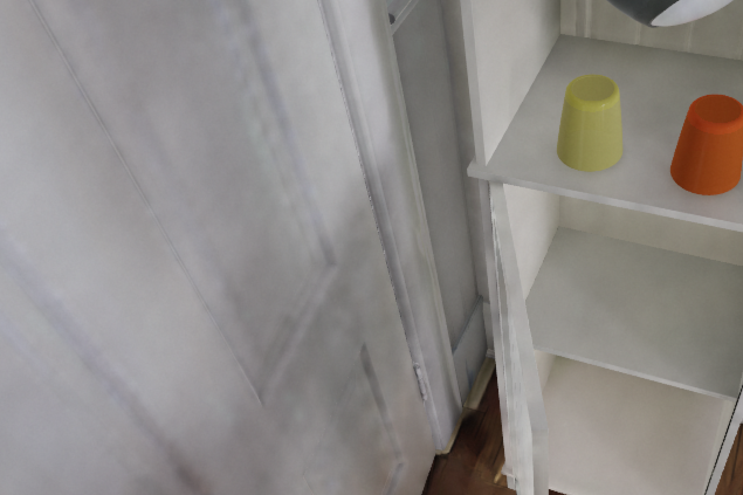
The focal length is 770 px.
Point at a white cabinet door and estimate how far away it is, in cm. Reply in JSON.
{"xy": [528, 384], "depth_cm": 70.7}
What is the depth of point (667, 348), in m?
1.15
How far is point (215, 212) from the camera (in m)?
0.70
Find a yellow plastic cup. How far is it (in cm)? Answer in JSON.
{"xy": [586, 143], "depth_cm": 84.0}
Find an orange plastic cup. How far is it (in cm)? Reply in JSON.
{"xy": [714, 126], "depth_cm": 77.3}
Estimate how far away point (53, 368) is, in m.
0.55
